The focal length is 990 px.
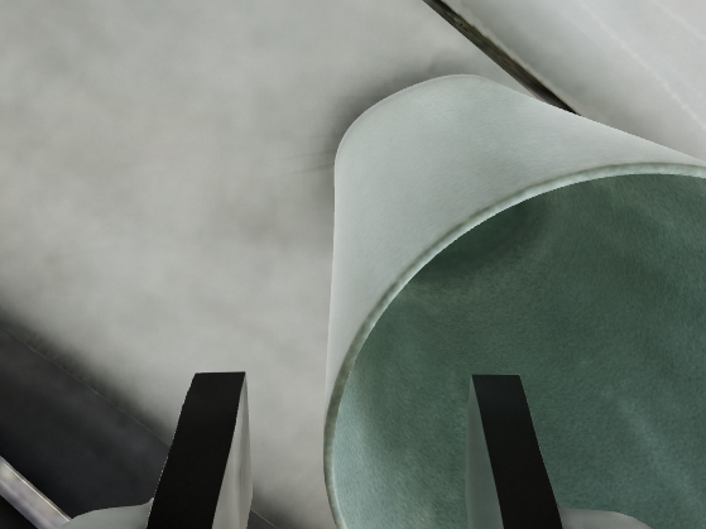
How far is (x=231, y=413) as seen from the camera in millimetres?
127

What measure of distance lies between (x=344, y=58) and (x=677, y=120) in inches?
3.42

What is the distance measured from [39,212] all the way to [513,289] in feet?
0.41

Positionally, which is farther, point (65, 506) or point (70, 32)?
point (65, 506)

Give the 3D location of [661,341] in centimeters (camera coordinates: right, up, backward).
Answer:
(6.6, -1.6, -21.2)

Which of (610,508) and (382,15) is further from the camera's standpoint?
(382,15)

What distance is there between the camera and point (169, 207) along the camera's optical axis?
0.26 meters

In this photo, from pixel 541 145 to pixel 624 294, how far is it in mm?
85

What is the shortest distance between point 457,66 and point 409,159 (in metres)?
0.08

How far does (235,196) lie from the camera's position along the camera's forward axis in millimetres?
265

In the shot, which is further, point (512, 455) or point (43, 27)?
point (43, 27)

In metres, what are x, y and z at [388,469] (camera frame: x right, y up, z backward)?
(0.007, -0.039, -0.190)

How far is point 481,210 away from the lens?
13.5cm

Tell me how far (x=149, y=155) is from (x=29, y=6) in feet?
0.15

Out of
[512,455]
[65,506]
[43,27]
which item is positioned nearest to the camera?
[512,455]

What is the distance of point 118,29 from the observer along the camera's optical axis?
9.61 inches

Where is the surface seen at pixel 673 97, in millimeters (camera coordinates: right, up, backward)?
(81, 42, -250)

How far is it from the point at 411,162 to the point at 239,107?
8.6 centimetres

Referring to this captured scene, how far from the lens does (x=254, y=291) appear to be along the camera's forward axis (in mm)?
276

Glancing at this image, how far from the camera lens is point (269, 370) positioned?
28.6 cm

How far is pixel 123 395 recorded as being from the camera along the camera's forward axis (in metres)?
0.28

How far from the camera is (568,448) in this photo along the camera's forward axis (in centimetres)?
21.1

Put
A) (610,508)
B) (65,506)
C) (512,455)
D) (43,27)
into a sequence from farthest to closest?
(65,506) → (43,27) → (610,508) → (512,455)
